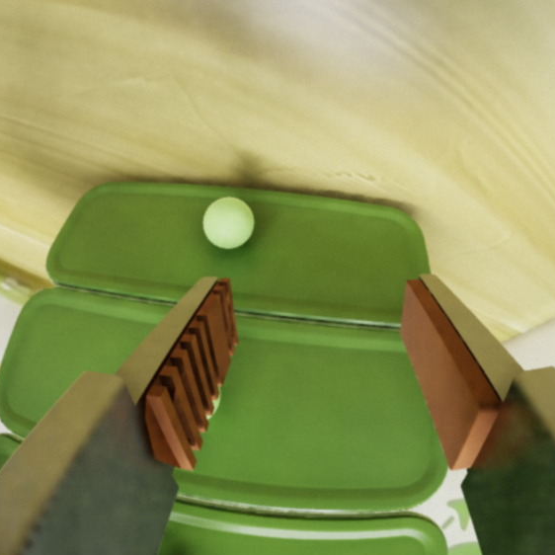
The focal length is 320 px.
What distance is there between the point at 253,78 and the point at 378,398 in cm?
13.7

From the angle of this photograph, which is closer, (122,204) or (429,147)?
(429,147)

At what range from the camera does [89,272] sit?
0.13m

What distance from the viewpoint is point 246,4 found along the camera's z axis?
0.09m

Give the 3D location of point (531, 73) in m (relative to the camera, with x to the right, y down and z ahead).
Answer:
(0.104, -0.088, 0.084)

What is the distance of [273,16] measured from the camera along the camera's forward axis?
92 mm

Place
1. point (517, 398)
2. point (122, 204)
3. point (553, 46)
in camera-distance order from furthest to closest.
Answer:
point (122, 204) > point (553, 46) > point (517, 398)

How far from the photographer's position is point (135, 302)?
4.90 inches

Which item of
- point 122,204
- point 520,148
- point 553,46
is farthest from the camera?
point 122,204

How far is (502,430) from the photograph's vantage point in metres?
0.03

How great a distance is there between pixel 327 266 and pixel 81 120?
0.501 ft

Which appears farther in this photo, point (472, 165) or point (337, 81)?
point (472, 165)

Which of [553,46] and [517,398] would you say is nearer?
[517,398]

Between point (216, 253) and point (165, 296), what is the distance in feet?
0.10

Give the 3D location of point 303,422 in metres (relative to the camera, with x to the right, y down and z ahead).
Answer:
(0.008, 0.050, 0.103)

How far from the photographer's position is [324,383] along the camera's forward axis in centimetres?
11.1

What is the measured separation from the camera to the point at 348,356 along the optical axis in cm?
11.6

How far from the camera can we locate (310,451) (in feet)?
0.32

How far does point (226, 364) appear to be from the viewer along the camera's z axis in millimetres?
63

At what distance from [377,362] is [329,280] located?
4.0cm

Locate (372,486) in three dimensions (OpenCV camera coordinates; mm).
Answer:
(31, 72, 90)

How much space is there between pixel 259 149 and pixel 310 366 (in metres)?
0.10

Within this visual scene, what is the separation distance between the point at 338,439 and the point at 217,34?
159 mm
